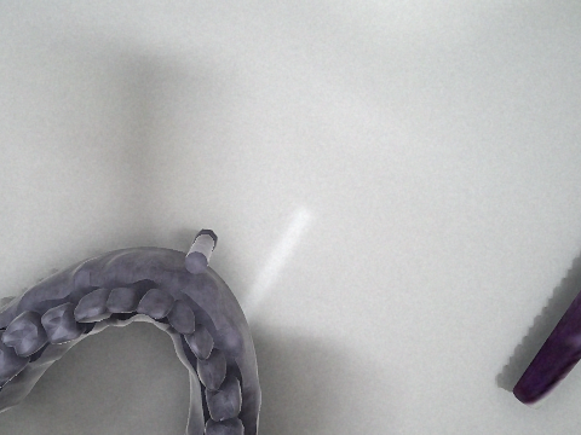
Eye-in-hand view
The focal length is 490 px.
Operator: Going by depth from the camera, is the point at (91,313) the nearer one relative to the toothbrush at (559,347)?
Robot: yes
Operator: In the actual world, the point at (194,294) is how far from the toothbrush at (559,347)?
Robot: 3.5 in
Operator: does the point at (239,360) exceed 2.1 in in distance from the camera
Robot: yes
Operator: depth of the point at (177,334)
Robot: 4.1 in
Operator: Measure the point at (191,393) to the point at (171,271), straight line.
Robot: 1.3 in
